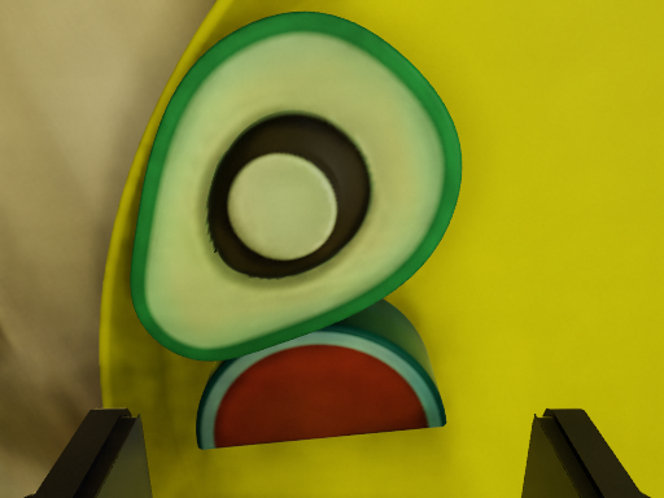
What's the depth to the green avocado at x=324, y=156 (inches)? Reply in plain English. Depth: 3.4 inches.
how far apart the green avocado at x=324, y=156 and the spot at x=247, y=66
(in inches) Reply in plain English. 0.7 inches or so.
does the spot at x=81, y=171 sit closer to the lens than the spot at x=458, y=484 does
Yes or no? Yes.
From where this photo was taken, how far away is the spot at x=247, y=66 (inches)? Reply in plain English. 3.4 inches or so.
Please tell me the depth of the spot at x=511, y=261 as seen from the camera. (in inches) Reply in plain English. Depth: 4.9 inches.
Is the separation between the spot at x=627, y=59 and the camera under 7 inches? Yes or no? Yes.
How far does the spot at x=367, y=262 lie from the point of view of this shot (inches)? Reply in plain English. It's roughly 3.8 inches from the lens.
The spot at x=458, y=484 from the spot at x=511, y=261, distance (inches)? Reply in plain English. About 2.4 inches, straight-line.
